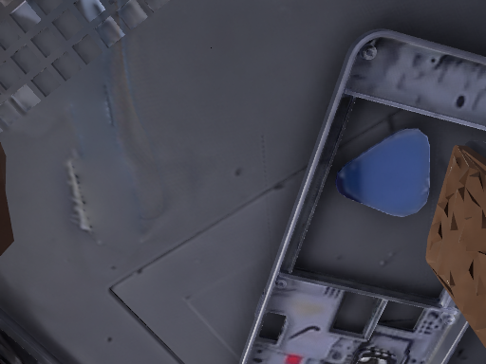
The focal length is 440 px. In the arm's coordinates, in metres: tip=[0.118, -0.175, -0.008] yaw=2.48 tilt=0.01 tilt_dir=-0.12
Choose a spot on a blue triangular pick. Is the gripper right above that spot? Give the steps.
Blue triangular pick: at (366, 182)
Where the gripper would land: (231, 121)
Offset right in the picture: about 0.044 m
Offset up in the picture: about -0.017 m
Picture right, in the arm's axes = (cos(yaw), sin(yaw)) = (cos(2.48), sin(2.48)) = (-0.789, 0.614)
Picture up, in the arm's axes = (-sin(yaw), cos(yaw)) = (-0.614, -0.789)
Move = offset right * picture right + offset up * picture up = 0.044 * (-0.789, 0.614) + (-0.017) * (-0.614, -0.789) = (-0.024, 0.040) m
Goal = tip + move = (0.118, -0.175) + (-0.024, 0.040) = (0.094, -0.135) m
Length of the move = sqrt((-0.024)^2 + 0.040^2) = 0.047 m
Lined up (within 0.02 m)? 0.047 >= 0.02, so no
